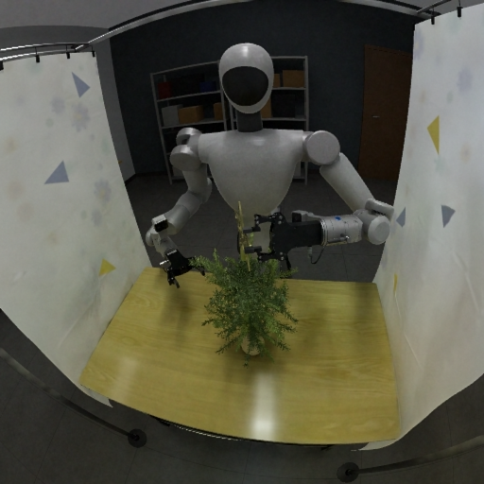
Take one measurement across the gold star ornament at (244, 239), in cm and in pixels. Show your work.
True size: about 14.2 cm
Opposite edges: (238, 201), (249, 271)
Size in the image = sqrt((249 - 238)^2 + (271 - 201)^2) = 71 px
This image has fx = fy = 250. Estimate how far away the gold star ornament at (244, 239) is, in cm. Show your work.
Depth = focal length * true size / size in the image = 250 * 14.2 / 71 = 50.0 cm
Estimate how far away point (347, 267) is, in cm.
200.3
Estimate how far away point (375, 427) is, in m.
0.457
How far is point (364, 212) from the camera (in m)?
0.476
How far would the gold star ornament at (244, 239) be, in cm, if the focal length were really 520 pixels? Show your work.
Depth = focal length * true size / size in the image = 520 * 14.2 / 71 = 104.0 cm
